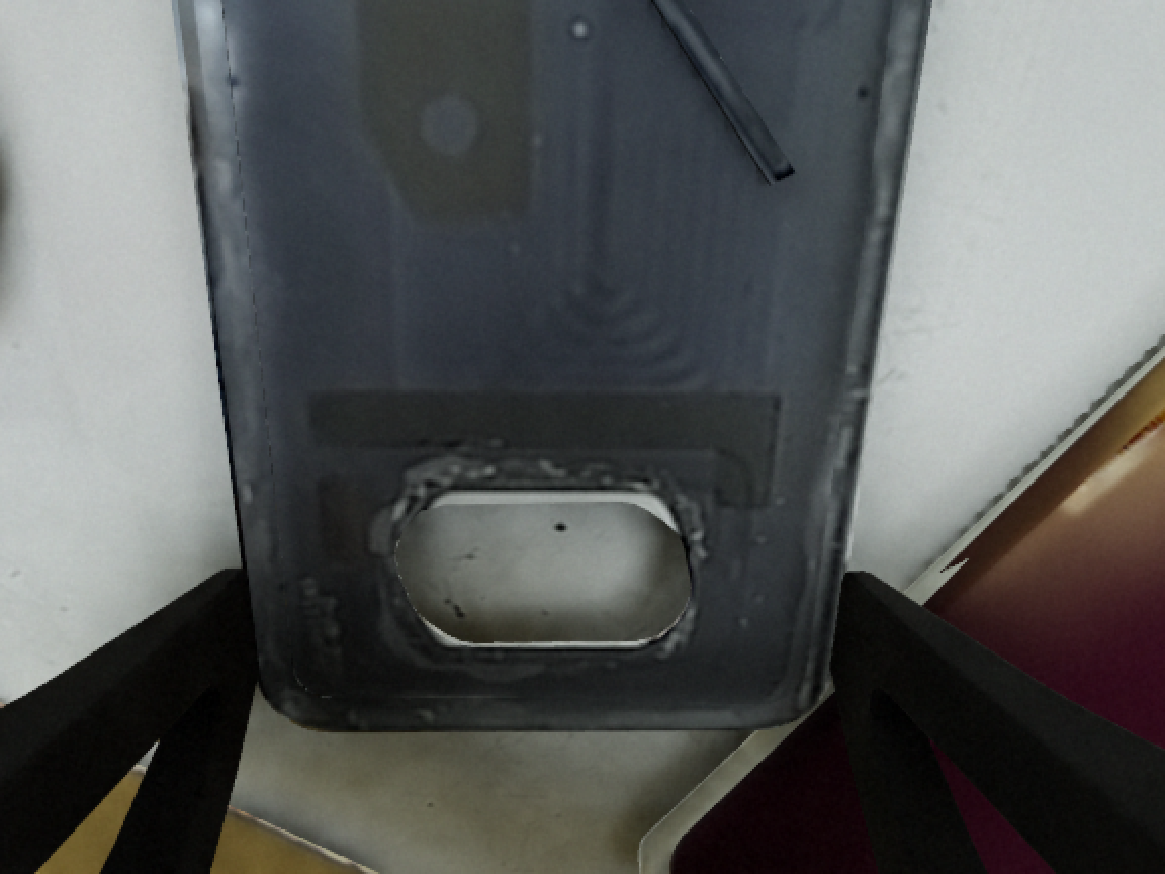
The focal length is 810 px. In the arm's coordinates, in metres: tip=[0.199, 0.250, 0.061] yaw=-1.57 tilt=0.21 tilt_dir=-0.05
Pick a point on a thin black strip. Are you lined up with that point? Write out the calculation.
Thin black strip: pixel (686, 35)
Going straight down, the gripper lands at: (544, 526)
Offset right in the image ≈ 0.014 m
Offset up in the image ≈ 0.069 m
Image right, in the arm's axes = (cos(yaw), sin(yaw)) = (cos(-1.57), sin(-1.57)) = (0.001, -1.000)
Image up, in the arm's axes = (-sin(yaw), cos(yaw)) = (1.000, 0.001)
Move = offset right × image right + offset up × image up = 0.014 × (0.001, -1.000) + 0.069 × (1.000, 0.001) = (0.069, -0.014) m
Target = tip + move = (0.199, 0.250) + (0.069, -0.014) = (0.268, 0.236) m
Distance to move = √(0.069² + (-0.014)²) = 0.070 m
Lined up (within 0.02 m)? 0.070 ≥ 0.02, so no
